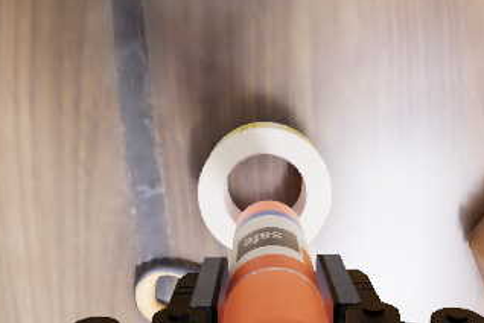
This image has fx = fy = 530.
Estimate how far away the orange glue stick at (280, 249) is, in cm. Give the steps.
True size ≈ 2.4 cm
Opposite edges: (231, 251), (308, 249)
Apparent size = √((308 - 231)² + (251 - 249)²) = 77 px
Depth = focal length · true size / apparent size = 530 · 2.4 / 77 = 16.5 cm
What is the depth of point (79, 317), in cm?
30.2
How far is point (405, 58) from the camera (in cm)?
25.4
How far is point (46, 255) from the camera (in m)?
0.294
